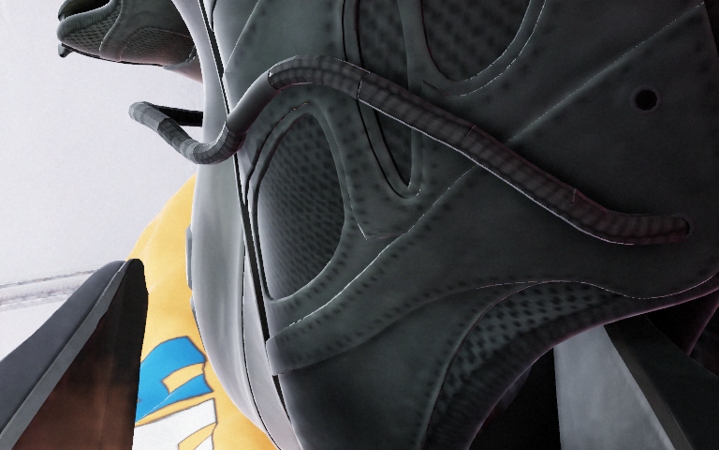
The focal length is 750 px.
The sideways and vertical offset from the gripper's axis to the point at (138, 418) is four inches to the left and six inches down.
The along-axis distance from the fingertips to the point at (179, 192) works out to fourteen inches.
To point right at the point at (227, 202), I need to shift one inch to the left and one inch up.
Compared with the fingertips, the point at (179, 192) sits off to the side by five inches to the left.
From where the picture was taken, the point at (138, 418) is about fourteen inches away.
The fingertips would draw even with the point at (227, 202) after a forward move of one inch.
